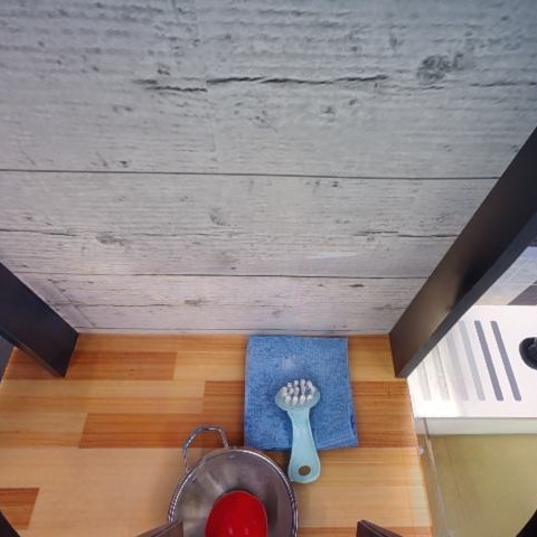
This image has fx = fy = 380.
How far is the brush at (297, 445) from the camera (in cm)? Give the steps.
True size ≈ 8.3 cm
Edge pixels: (297, 380), (297, 482)
Size in the image = 482 - 380 = 102 px
Depth = focal length * true size / size in the image = 380 * 8.3 / 102 = 30.9 cm
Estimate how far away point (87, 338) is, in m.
0.38
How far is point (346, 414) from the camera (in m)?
0.34
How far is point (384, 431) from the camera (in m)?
0.35
